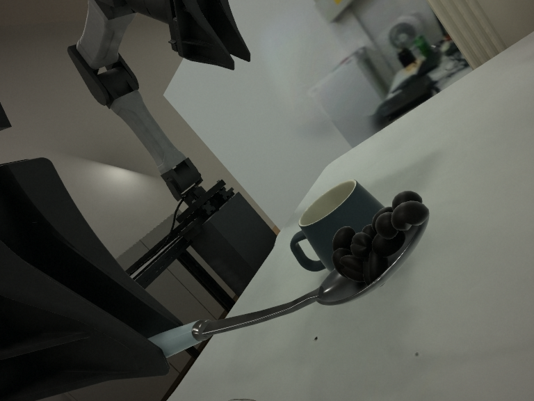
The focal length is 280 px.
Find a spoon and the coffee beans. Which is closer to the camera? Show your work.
Spoon: at (195, 335), depth ≈ 11.1 cm
Coffee beans: at (340, 250), depth ≈ 8.9 cm
Comparison: 8.9 < 11.1
Closer: coffee beans
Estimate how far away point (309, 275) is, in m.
0.403
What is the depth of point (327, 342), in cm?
26.6
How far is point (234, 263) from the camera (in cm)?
72.8
